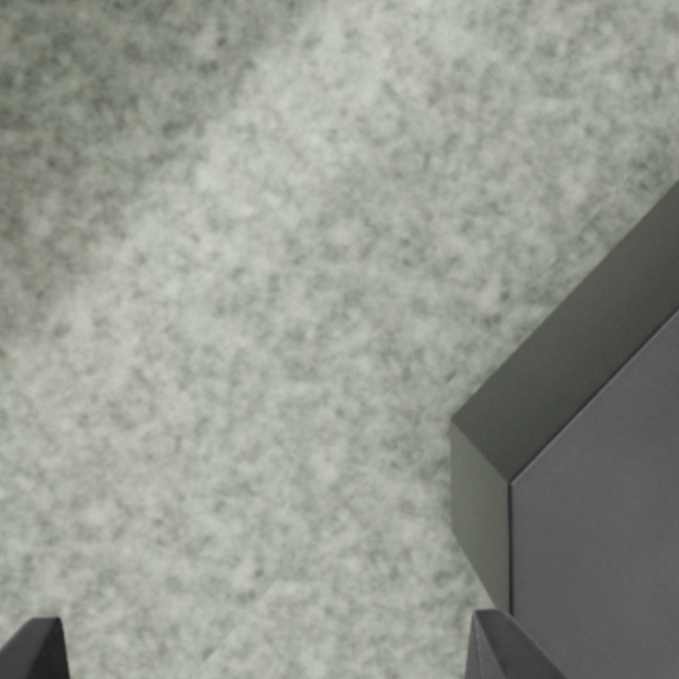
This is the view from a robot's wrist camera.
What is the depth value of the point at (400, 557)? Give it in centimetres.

85.3

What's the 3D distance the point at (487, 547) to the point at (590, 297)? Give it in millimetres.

198

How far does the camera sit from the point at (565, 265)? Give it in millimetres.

836

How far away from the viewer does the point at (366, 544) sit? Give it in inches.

33.5

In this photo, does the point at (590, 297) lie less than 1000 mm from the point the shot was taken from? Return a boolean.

true

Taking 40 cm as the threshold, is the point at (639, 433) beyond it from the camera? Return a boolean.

true

